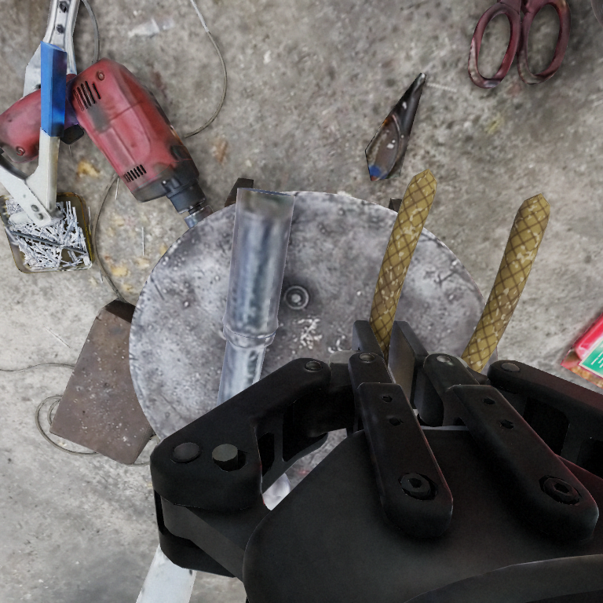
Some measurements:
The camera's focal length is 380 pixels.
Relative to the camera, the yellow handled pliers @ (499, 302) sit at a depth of 15 cm.
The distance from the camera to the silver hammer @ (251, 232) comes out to 18 cm.
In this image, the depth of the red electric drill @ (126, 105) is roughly 38 cm.
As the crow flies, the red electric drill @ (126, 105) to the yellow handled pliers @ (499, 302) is 40 cm.
